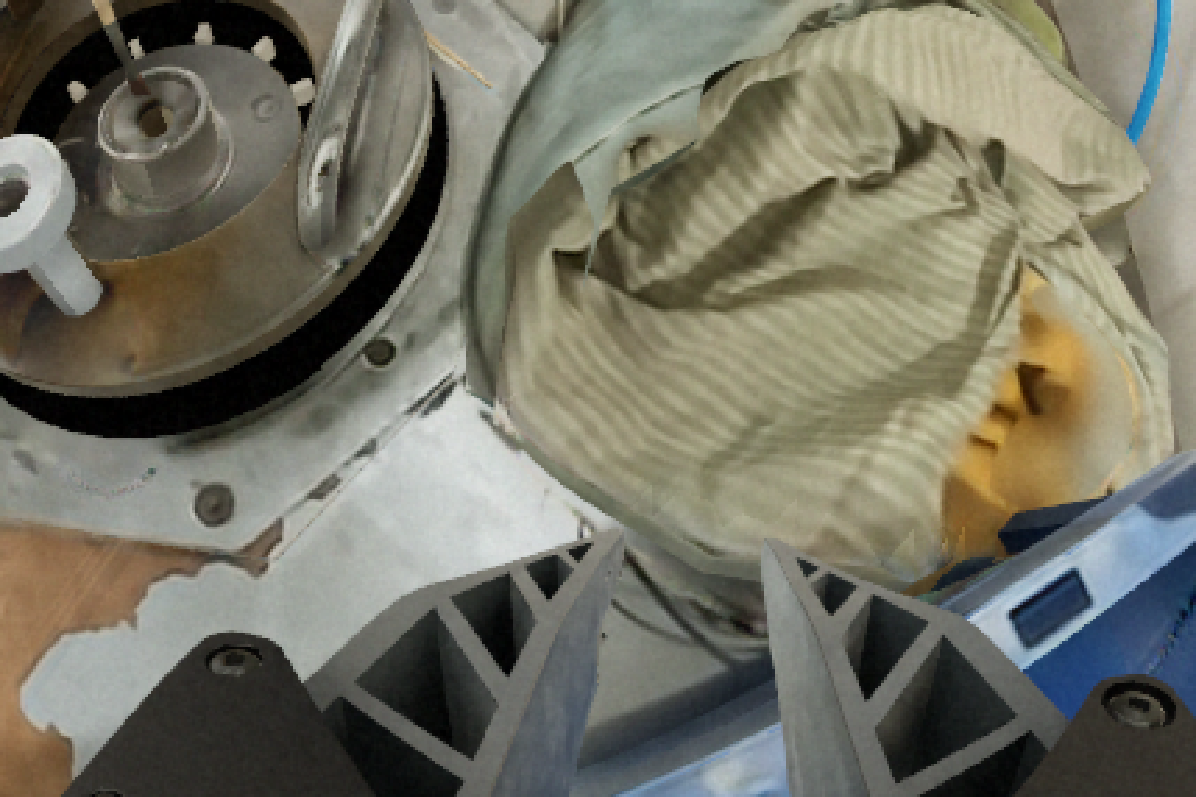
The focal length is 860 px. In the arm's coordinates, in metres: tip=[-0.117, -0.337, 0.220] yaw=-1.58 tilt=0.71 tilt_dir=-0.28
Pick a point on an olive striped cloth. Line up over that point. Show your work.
Olive striped cloth: at (882, 229)
Spot straight below the gripper: (570, 636)
Offset right in the picture ~ 0.093 m
Offset up in the picture ~ 0.149 m
Picture right, in the arm's axes = (cos(yaw), sin(yaw)) = (cos(-1.58), sin(-1.58)) = (-0.009, -1.000)
Picture up, in the arm's axes = (-sin(yaw), cos(yaw)) = (1.000, -0.009)
Move = offset right * picture right + offset up * picture up = 0.093 * (-0.009, -1.000) + 0.149 * (1.000, -0.009) = (0.148, -0.094) m
Goal = tip + move = (-0.117, -0.337) + (0.148, -0.094) = (0.031, -0.431) m
Distance to move = sqrt(0.148**2 + (-0.094)**2) = 0.175 m
Lined up before the move (within 0.02 m)? 0.175 >= 0.02, so no
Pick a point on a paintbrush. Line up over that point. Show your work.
Paintbrush: at (101, 6)
Spot straight below the gripper: (570, 636)
Offset right in the picture ~ -0.181 m
Offset up in the picture ~ 0.146 m
Picture right, in the arm's axes = (cos(yaw), sin(yaw)) = (cos(-1.58), sin(-1.58)) = (-0.009, -1.000)
Picture up, in the arm's axes = (-sin(yaw), cos(yaw)) = (1.000, -0.009)
Move = offset right * picture right + offset up * picture up = -0.181 * (-0.009, -1.000) + 0.146 * (1.000, -0.009) = (0.148, 0.180) m
Goal = tip + move = (-0.117, -0.337) + (0.148, 0.180) = (0.031, -0.157) m
Distance to move = sqrt(0.148**2 + 0.180**2) = 0.233 m
Lined up before the move (within 0.02 m)? 0.233 >= 0.02, so no
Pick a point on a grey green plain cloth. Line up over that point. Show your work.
Grey green plain cloth: at (737, 4)
Spot straight below the gripper: (570, 636)
Offset right in the picture ~ 0.036 m
Offset up in the picture ~ 0.260 m
Picture right, in the arm's axes = (cos(yaw), sin(yaw)) = (cos(-1.58), sin(-1.58)) = (-0.009, -1.000)
Picture up, in the arm's axes = (-sin(yaw), cos(yaw)) = (1.000, -0.009)
Move = offset right * picture right + offset up * picture up = 0.036 * (-0.009, -1.000) + 0.260 * (1.000, -0.009) = (0.260, -0.038) m
Goal = tip + move = (-0.117, -0.337) + (0.260, -0.038) = (0.143, -0.375) m
Distance to move = sqrt(0.260**2 + (-0.038)**2) = 0.263 m
Lined up before the move (within 0.02 m)? 0.263 >= 0.02, so no
